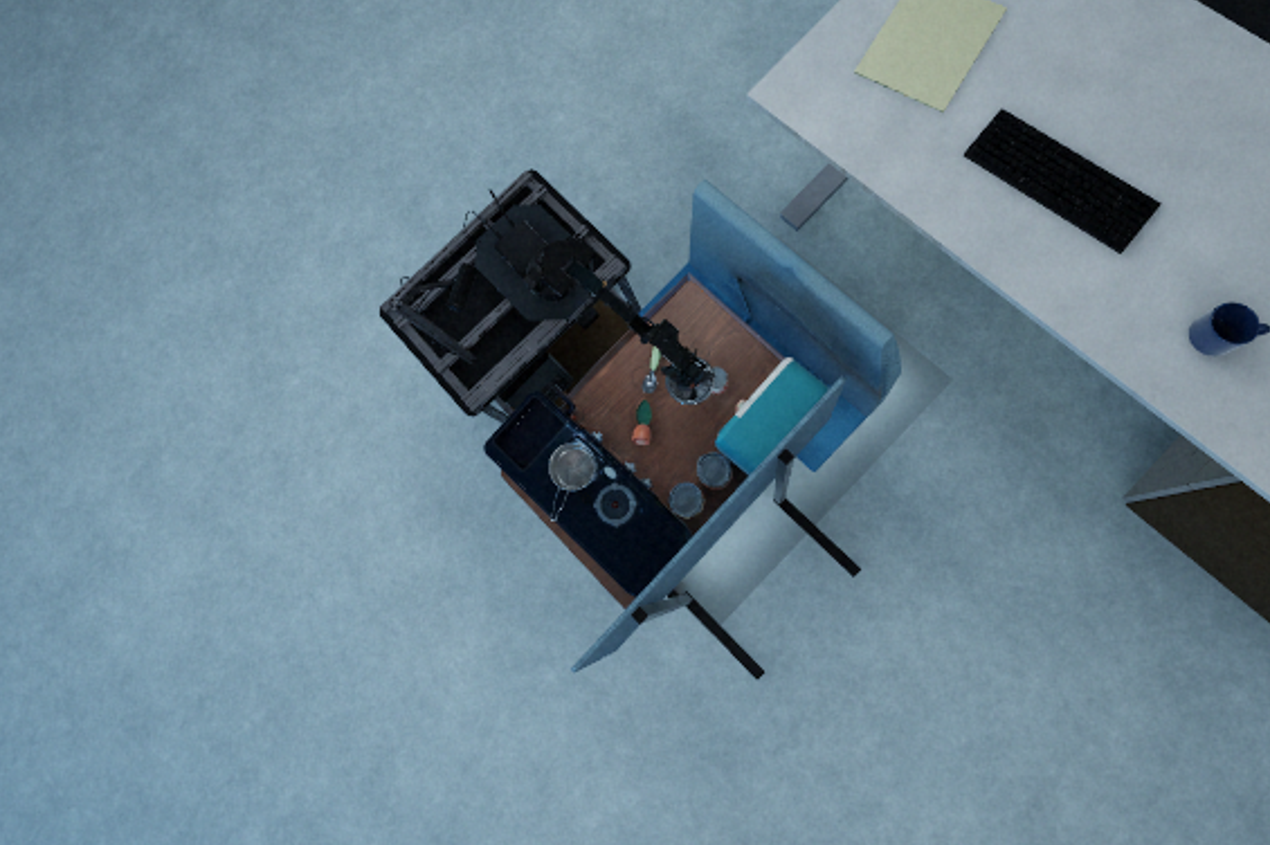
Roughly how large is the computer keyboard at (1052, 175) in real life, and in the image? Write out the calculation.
True size ≈ 35.8 cm
Edges: (980, 132), (1141, 229)
Apparent size = √((1141 − 980)² + (229 − 132)²) = 188 px
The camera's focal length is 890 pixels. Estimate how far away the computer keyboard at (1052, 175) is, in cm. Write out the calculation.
Distance = focal length × true size / apparent size = 890 × 35.8 / 188 = 169.5 cm
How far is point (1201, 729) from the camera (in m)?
2.13
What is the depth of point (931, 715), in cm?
224.1
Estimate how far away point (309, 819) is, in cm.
245.7
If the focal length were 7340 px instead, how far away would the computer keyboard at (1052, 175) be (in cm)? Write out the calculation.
Distance = focal length × true size / apparent size = 7340 × 35.8 / 188 = 1397.7 cm
